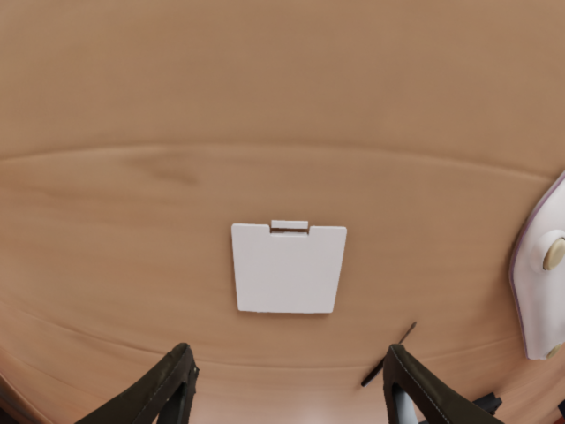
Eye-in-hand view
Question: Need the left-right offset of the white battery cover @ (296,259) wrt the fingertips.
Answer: Maybe 4 mm to the right.

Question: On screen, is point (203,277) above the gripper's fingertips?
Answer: Yes.

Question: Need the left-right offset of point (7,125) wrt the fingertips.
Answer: Maybe 193 mm to the left.

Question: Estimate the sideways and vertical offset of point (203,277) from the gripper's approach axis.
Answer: The gripper should go 50 mm to the left and 11 mm down.

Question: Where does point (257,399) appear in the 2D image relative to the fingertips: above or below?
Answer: In the 2D image, point (257,399) is below the fingertips.

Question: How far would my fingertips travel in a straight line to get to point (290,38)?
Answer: Estimated at 129 mm.

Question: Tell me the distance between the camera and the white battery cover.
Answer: Approximately 142 mm.

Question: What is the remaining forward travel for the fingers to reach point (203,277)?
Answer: 63 mm.

